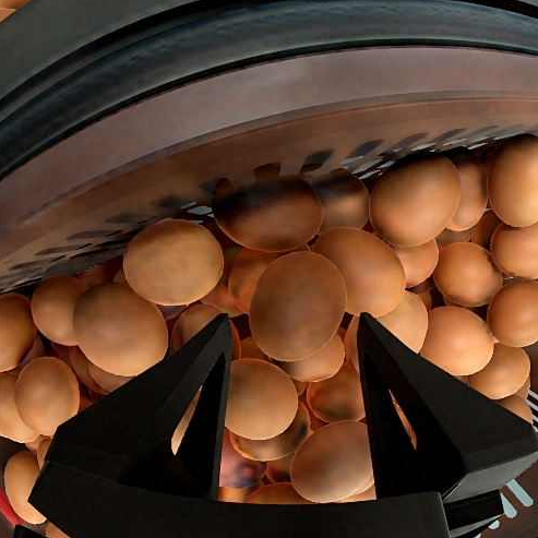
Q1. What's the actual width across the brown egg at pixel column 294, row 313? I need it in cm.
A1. approx. 4 centimeters

